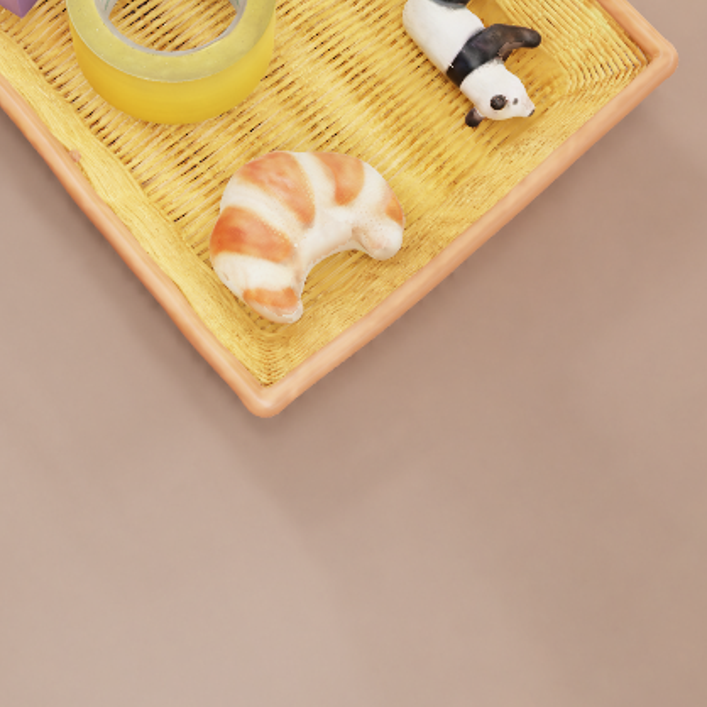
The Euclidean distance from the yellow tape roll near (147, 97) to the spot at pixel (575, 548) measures 0.314 m.
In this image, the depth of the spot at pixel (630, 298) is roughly 0.849 m.
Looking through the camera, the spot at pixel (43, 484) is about 0.797 m away.
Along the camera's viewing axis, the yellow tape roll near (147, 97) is 0.825 m out.
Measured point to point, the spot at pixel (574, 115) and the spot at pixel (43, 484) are 0.330 m apart.
